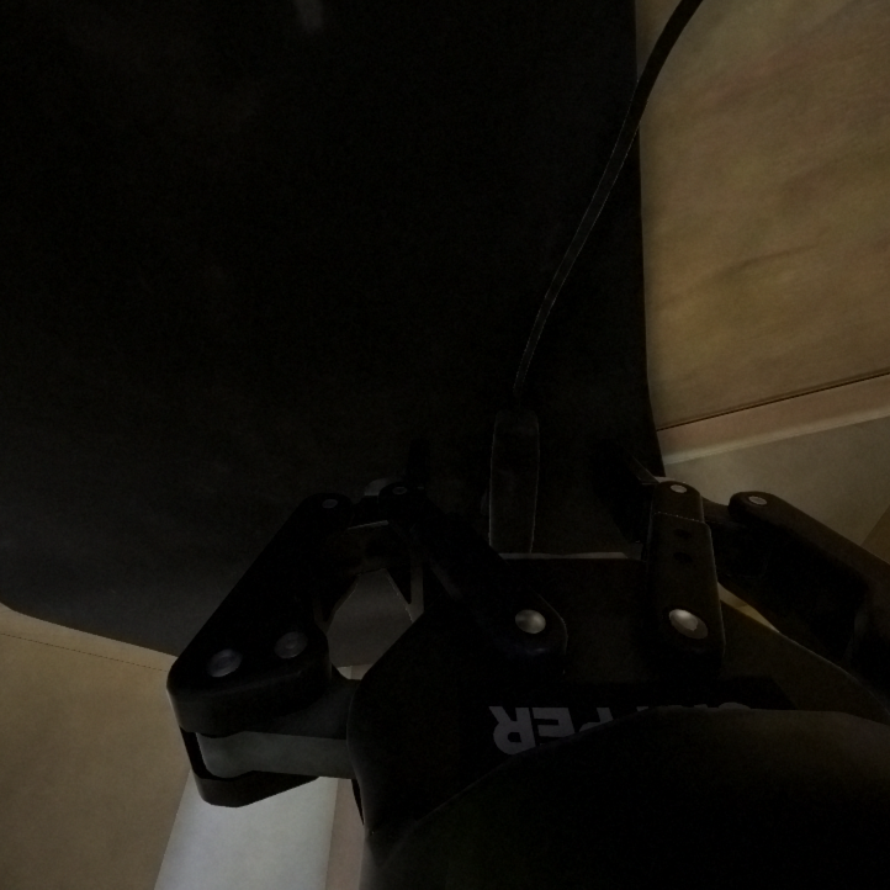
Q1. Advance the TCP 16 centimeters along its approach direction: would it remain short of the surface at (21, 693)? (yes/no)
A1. No

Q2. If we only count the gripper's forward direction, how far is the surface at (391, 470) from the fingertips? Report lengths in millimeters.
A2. 13 millimeters

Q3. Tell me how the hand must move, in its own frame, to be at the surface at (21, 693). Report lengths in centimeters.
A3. Left: 35.7 centimeters, down: 24.3 centimeters, forward: 8.8 centimeters

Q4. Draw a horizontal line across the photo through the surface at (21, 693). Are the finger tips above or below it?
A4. Above

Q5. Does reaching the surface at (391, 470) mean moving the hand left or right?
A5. Left

